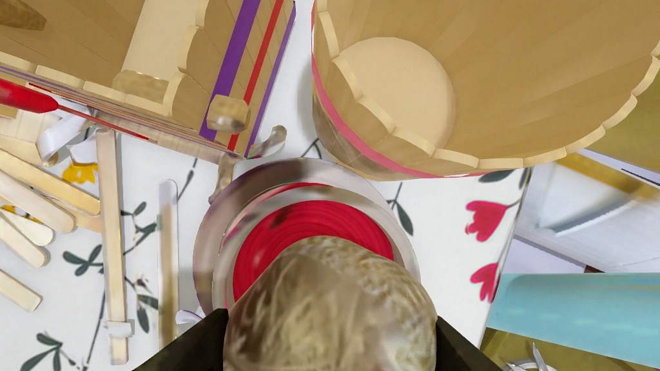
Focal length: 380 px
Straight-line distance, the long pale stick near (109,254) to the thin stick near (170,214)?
~32 mm.
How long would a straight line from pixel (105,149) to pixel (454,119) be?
~163 mm.
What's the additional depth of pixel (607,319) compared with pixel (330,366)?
~75 mm.
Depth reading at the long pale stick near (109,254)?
~173 mm.
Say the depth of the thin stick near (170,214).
~177 mm.
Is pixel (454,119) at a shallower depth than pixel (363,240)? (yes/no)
No.
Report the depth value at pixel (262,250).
~157 mm.
